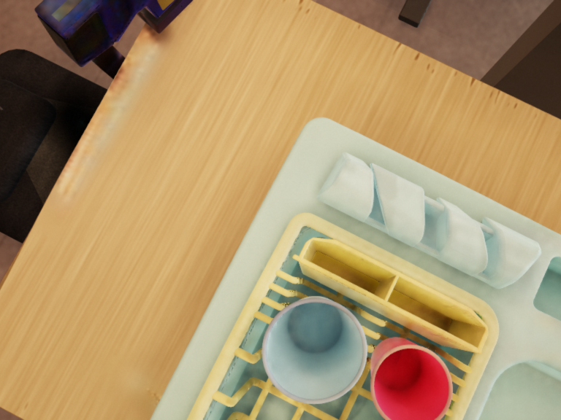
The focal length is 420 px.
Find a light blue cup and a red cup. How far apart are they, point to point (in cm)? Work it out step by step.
Light blue cup: at (323, 345), depth ~ 26.1 cm
Red cup: at (405, 381), depth ~ 26.0 cm
Difference in the image plane ~ 5.6 cm
Depth difference = 26.1 - 26.0 = 0.1 cm
Total distance = sqrt(difference in the image plane**2 + depth difference**2) = sqrt(5.6**2 + 0.1**2) = 5.6 cm
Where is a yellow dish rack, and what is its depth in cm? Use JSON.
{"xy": [371, 267], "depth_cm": 24.0}
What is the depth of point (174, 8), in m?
0.328
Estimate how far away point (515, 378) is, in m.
0.288
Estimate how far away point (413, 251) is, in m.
0.238
